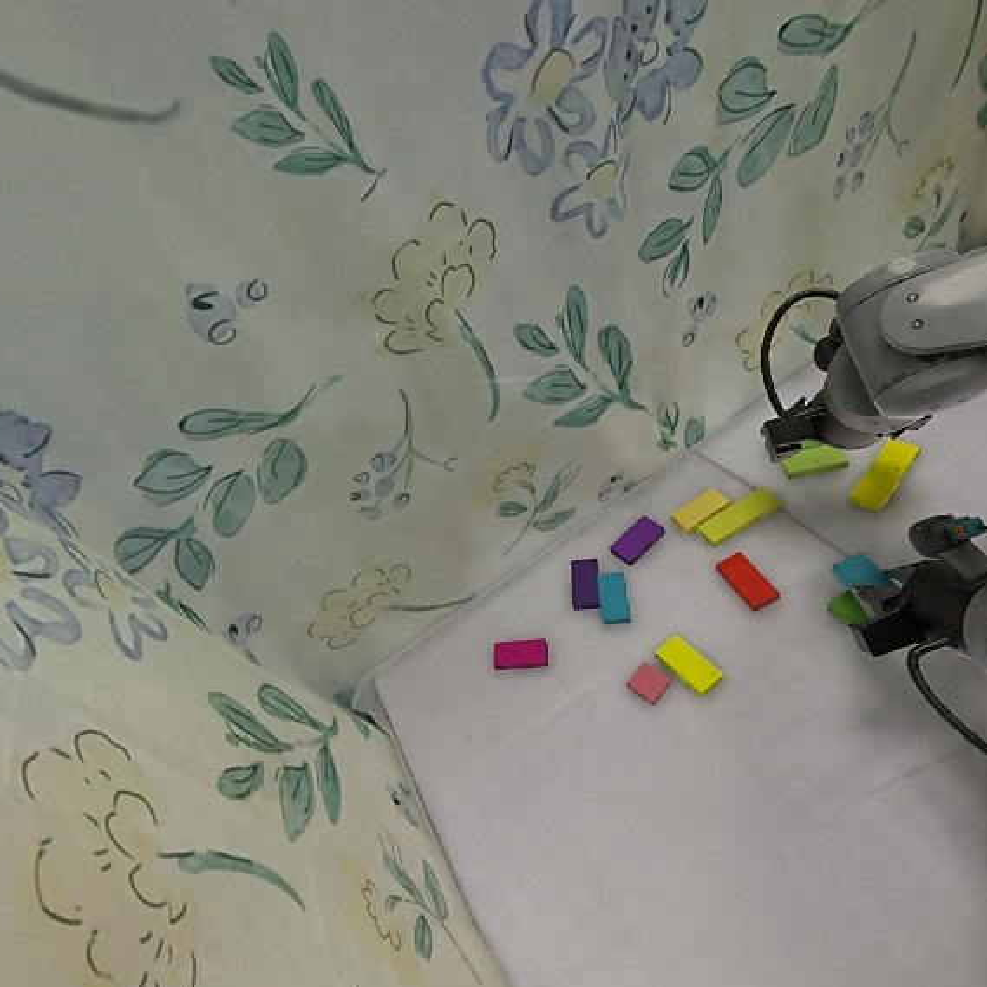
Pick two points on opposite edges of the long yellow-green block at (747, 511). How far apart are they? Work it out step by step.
Actual size ≈ 9.2 cm
Edges: (702, 539), (773, 495)
Size in pixels = √((773 - 702)² + (539 - 495)²) = 84 px
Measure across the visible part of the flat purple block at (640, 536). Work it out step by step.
Actual size ≈ 6.4 cm
Edges: (618, 558), (656, 522)
Size in pixels = √((656 - 618)² + (558 - 522)²) = 52 px
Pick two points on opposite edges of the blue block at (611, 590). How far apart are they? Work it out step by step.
Actual size ≈ 6.3 cm
Edges: (609, 572), (617, 624)
Size in pixels = √((617 - 609)² + (624 - 572)²) = 53 px
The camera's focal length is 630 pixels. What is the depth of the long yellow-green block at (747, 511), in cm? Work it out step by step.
Distance = focal length · actual size / size in pixels = 630 · 9.2 / 84 = 69.0 cm
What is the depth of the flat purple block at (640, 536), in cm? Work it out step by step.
Distance = focal length · actual size / size in pixels = 630 · 6.4 / 52 = 77.5 cm
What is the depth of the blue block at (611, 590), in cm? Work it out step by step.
Distance = focal length · actual size / size in pixels = 630 · 6.3 / 53 = 74.9 cm
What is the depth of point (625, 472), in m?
0.771
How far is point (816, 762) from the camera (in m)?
0.554
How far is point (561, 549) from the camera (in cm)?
78.9
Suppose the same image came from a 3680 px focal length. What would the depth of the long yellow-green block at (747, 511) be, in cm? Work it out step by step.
Distance = focal length · actual size / size in pixels = 3680 · 9.2 / 84 = 403.0 cm
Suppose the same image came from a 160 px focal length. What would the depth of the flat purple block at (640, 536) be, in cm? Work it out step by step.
Distance = focal length · actual size / size in pixels = 160 · 6.4 / 52 = 19.7 cm
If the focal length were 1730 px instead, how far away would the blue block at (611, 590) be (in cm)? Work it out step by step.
Distance = focal length · actual size / size in pixels = 1730 · 6.3 / 53 = 205.6 cm
